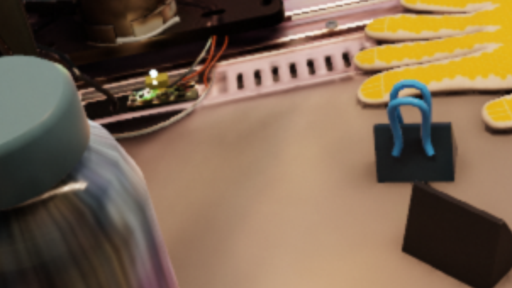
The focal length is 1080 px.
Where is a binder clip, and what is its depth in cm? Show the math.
Location: (436, 149)
Edge pixels: (373, 131), (454, 131)
Apparent span = 454 − 373 = 81 px
Physical span ≈ 4.1 cm
Depth = focal length × physical span ÷ apparent span = 1080 × 4.1 ÷ 81 = 54.7 cm
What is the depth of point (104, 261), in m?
0.320
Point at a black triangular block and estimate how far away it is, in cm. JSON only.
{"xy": [478, 232], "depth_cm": 48.0}
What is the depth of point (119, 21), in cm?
66.7
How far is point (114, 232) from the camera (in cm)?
32.3
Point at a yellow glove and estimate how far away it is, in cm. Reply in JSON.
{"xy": [499, 48], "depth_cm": 61.7}
